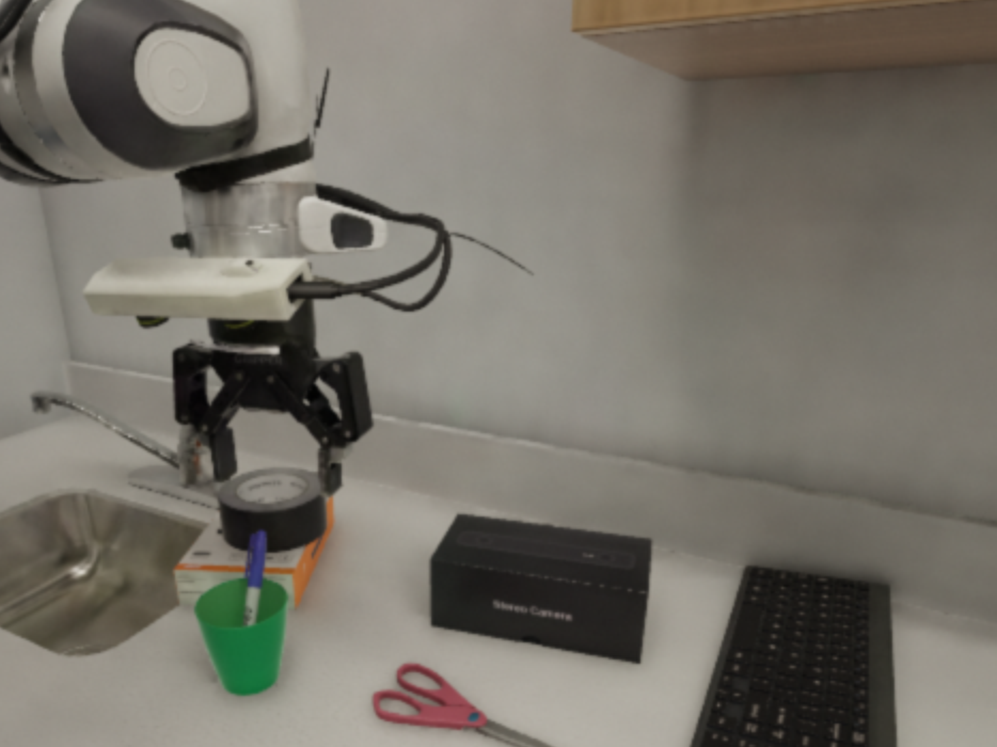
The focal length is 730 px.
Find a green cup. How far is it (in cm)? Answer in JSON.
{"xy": [238, 666], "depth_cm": 60.9}
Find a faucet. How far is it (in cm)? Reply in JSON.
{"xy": [206, 472], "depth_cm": 100.1}
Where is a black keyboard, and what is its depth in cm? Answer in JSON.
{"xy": [784, 654], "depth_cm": 65.0}
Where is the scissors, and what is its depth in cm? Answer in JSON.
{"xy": [451, 711], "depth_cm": 59.7}
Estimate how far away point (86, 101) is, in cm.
35.0
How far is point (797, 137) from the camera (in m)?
0.68
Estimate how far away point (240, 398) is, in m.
0.53
